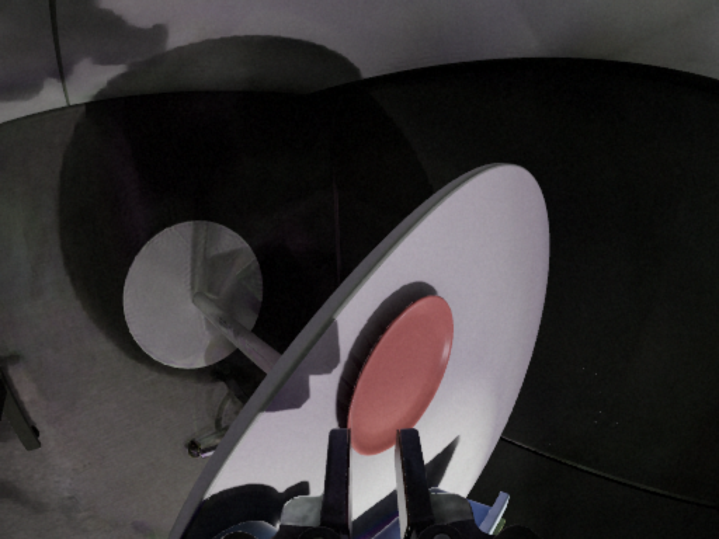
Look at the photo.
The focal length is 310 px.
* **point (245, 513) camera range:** 10 centimeters
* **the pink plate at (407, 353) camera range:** 17 centimeters
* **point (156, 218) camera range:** 91 centimeters
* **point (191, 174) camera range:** 97 centimeters
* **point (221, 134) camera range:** 101 centimeters
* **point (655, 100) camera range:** 50 centimeters
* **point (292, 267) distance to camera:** 142 centimeters
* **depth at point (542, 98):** 75 centimeters
